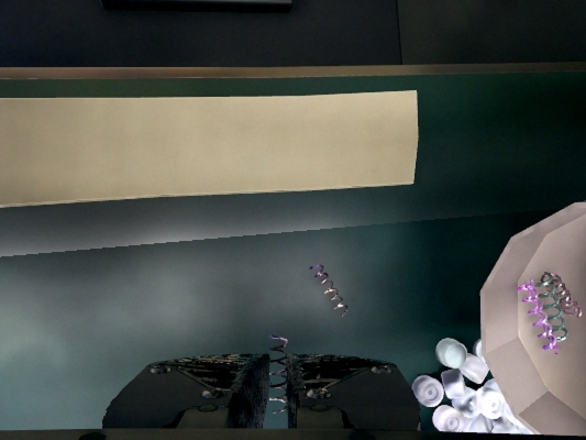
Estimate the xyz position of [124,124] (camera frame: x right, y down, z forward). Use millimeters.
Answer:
(-66, -37, 193)

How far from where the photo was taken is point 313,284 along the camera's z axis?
21.6 centimetres

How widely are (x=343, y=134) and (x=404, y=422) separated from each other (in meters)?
0.148

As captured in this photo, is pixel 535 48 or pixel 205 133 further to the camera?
pixel 535 48

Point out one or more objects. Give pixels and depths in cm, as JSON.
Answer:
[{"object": "coil spring", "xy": [554, 328], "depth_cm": 16.7}, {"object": "beige strip", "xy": [369, 144], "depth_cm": 21.7}]

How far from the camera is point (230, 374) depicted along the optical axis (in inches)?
4.59

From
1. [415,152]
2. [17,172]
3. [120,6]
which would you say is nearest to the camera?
[17,172]

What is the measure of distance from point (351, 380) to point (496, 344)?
6.3cm

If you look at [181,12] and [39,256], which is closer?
[39,256]

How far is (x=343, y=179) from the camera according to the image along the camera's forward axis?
0.214m

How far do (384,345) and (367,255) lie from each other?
0.042 m

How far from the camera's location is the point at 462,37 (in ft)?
3.538

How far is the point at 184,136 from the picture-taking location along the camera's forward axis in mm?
198

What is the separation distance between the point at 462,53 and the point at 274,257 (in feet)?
3.348

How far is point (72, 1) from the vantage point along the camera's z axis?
622 millimetres

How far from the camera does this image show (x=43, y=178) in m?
0.186

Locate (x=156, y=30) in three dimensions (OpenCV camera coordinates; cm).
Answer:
(-17.9, -24.9, 64.5)

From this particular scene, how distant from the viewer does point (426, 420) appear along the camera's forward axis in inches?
8.92
